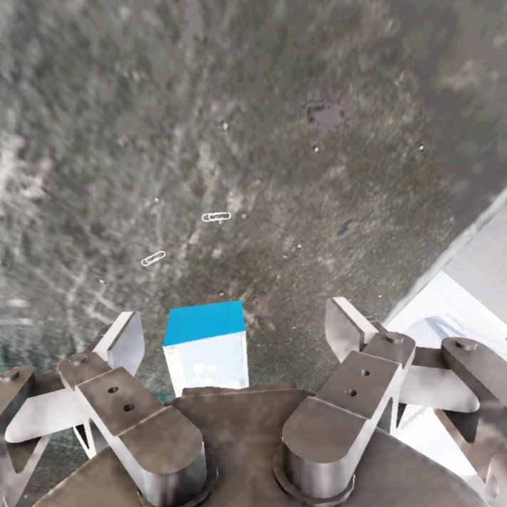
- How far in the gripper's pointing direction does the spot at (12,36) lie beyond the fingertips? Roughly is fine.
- 0.13 m in the pointing direction.
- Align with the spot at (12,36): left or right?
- Left, as far as I can tell.
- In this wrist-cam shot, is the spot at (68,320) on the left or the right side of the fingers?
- Confirmed: left.
